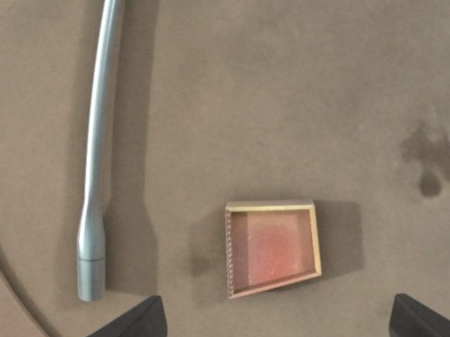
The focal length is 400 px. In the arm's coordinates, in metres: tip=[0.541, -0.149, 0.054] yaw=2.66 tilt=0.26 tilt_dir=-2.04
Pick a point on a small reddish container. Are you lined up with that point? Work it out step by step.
Small reddish container: pixel (267, 254)
Spot straight below the gripper: (276, 247)
Gap right in the image ≈ -0.004 m
Gap up in the image ≈ -0.003 m
Image right, in the arm's axes = (cos(yaw), sin(yaw)) = (cos(2.66), sin(2.66)) = (-0.886, 0.463)
Image up, in the arm's axes = (-sin(yaw), cos(yaw)) = (-0.463, -0.886)
Move = gap right × image right + gap up × image up = -0.004 × (-0.886, 0.463) + (-0.003) × (-0.463, -0.886) = (0.005, 0.001) m
Target = tip + move = (0.541, -0.149) + (0.005, 0.001) = (0.546, -0.148) m
Distance to move = √(0.005² + 0.001²) = 0.005 m
Lined up (within 0.02 m)? 0.005 < 0.02, so yes
